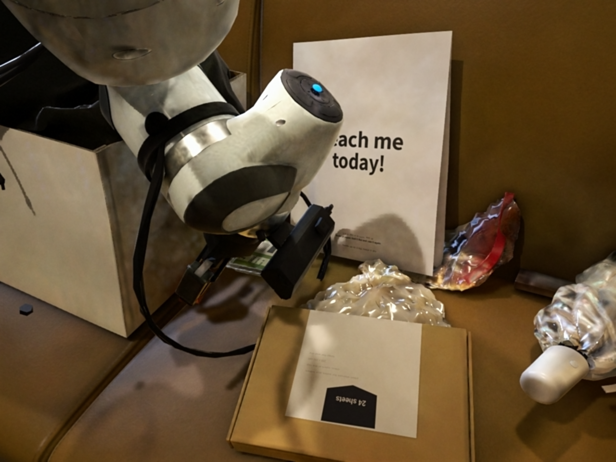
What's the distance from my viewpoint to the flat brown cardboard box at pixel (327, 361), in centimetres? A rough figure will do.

54 cm.

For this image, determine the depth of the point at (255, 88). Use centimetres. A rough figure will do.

80 cm.

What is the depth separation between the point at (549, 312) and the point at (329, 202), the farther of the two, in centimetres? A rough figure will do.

17 cm.

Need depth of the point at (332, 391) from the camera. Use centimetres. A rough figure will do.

51 cm.

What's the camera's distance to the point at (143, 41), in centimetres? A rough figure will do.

21 cm.

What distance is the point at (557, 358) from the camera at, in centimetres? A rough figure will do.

49 cm.

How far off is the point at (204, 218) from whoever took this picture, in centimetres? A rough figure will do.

42 cm.

